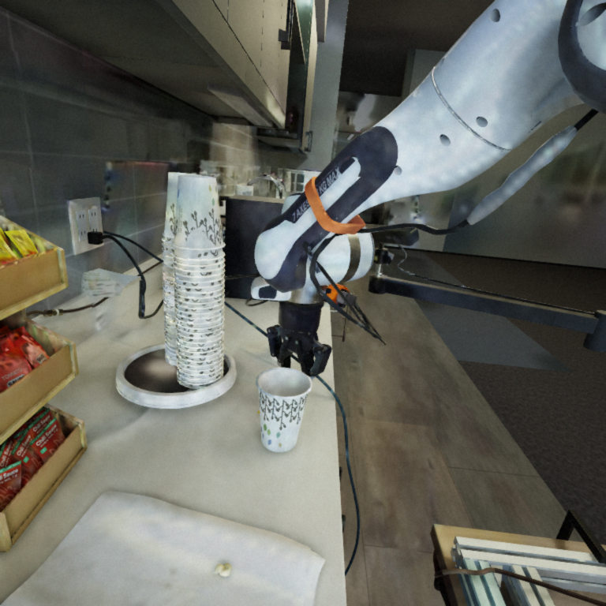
Please report the distance between the lens and the paper cup at pixel (282,409).
Options: 56.0 cm | 112.0 cm | 79.2 cm
56.0 cm
Distance, the chili sauce packet at pixel (50,439) to the paper cup at pixel (282,409)?
Options: 54.7 cm | 31.2 cm
31.2 cm
Distance of point (359,158) from camera < 80 cm?
Options: No | Yes
Yes
If you measured straight from point (172,547) to the mustard packet at pixel (29,250) with a ruler, what would you get?
Options: 38.1 cm | 25.0 cm
38.1 cm
is the round tray at pixel (145,375) behind the chili sauce packet at pixel (50,439) depth-wise
Options: Yes | No
Yes
